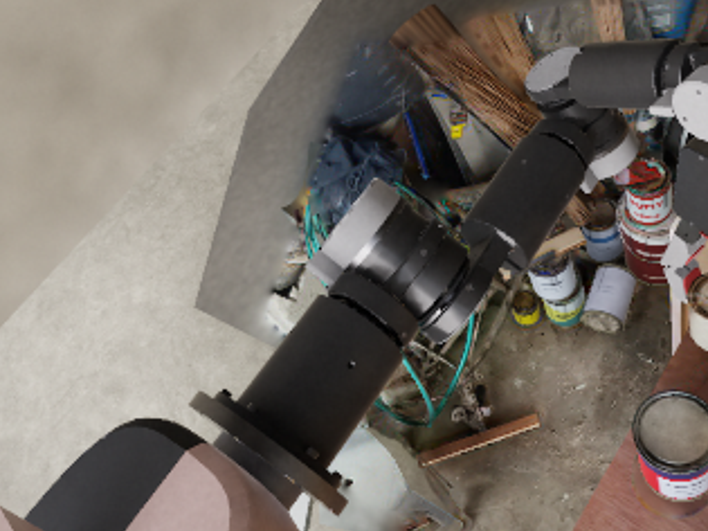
Q: what depth is the wooden batten near column 527, row 426 at
I need it in feet.
A: 6.6 ft
Q: Tell me how far into the scene the white can near column 605, row 291 sits, measured from the camera. I need it in feet.
A: 6.6 ft
Q: What is the depth value of pixel column 650, row 203? I need it in feet.
A: 6.1 ft
Q: For this image, determine the depth of pixel column 641, row 273. I need it in feet.
A: 6.8 ft
Q: How far are the white can near column 605, row 291 and the wooden batten near column 527, row 426 from each other? I need it in feet.
A: 1.2 ft
Q: need distance pixel column 603, row 318 to pixel column 551, row 259
I need it in feet.
A: 0.7 ft
